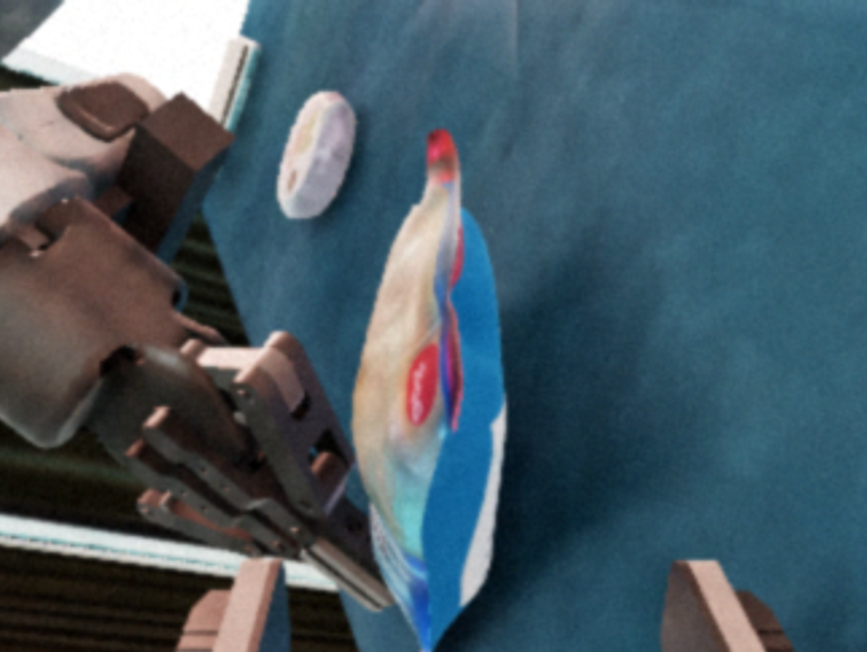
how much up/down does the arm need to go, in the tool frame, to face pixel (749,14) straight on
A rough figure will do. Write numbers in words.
Up by nine centimetres

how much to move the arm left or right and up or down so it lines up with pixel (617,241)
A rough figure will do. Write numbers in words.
Right by five centimetres and up by three centimetres

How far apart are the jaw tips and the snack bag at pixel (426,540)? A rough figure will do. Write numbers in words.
Eight centimetres

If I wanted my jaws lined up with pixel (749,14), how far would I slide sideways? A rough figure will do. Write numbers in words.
Right by eight centimetres

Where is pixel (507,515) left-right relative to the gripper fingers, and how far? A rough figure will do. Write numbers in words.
Right by two centimetres

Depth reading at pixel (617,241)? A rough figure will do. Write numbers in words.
Twenty-eight centimetres

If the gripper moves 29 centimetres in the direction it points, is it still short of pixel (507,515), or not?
No

